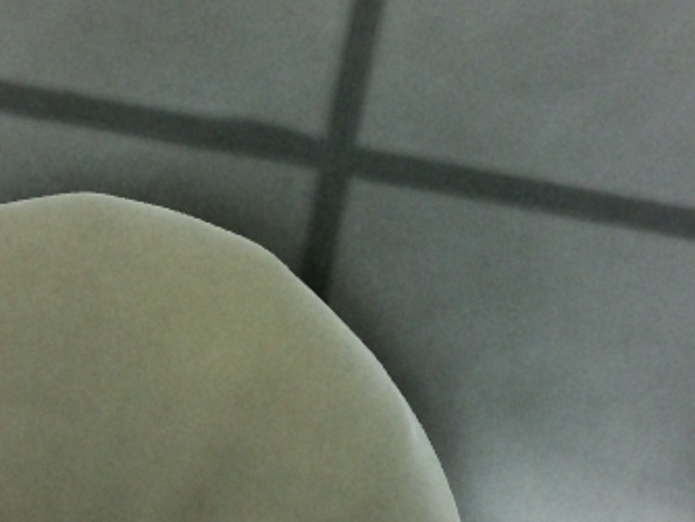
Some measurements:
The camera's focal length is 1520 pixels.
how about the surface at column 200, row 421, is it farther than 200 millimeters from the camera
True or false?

false

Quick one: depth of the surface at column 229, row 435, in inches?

3 inches

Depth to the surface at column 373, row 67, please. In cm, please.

12 centimeters

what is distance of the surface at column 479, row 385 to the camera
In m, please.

0.11 meters

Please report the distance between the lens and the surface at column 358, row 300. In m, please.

0.11 meters

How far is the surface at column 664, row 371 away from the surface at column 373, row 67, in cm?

3 centimeters

